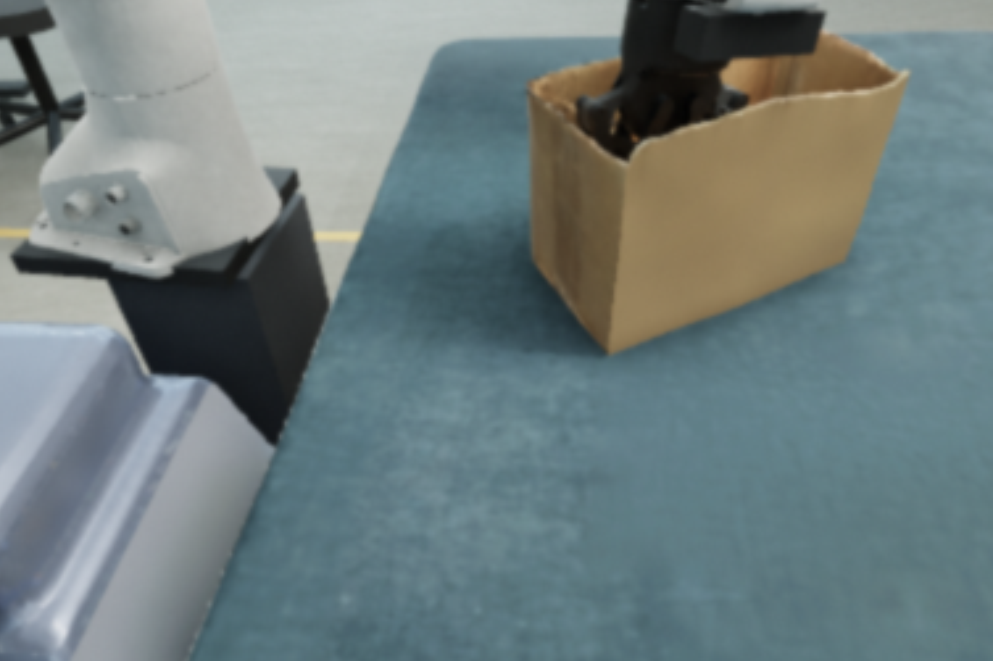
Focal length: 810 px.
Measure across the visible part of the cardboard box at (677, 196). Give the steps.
Physical size ~ 25.8 cm
Opposite edges: (529, 216), (876, 171)
Apparent size = sqrt((876 - 529)**2 + (216 - 171)**2) = 350 px
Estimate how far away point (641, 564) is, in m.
0.460
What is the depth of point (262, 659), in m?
0.430
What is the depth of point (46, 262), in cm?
70.2
